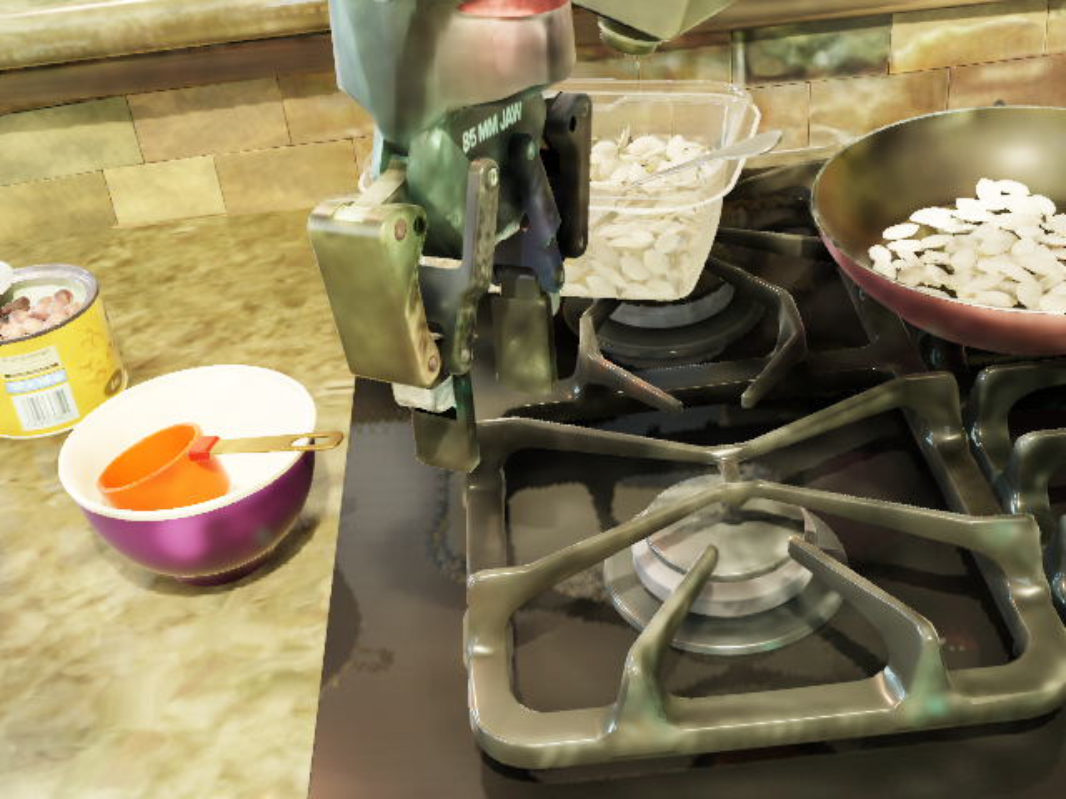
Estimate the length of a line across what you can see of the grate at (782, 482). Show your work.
Actual size ≈ 22.3 cm
Edges: (466, 515), (975, 462)
Size in pixels = √((975 − 466)² + (515 − 462)²) = 512 px
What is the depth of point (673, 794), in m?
0.501
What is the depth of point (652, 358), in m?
0.742
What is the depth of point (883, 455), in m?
0.653
